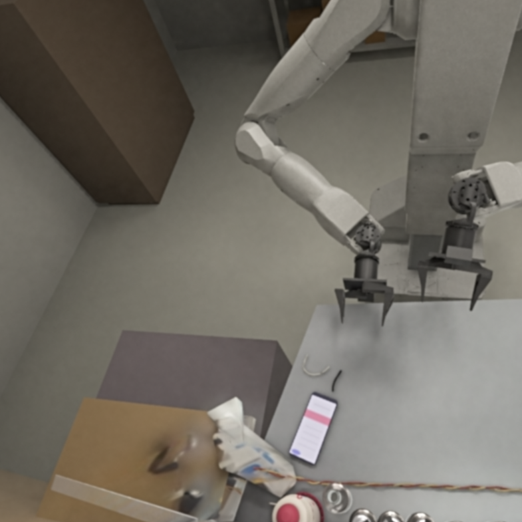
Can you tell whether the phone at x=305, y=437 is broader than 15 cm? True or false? false
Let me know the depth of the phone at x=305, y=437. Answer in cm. 93.2
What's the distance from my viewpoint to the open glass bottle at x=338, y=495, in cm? 73.0
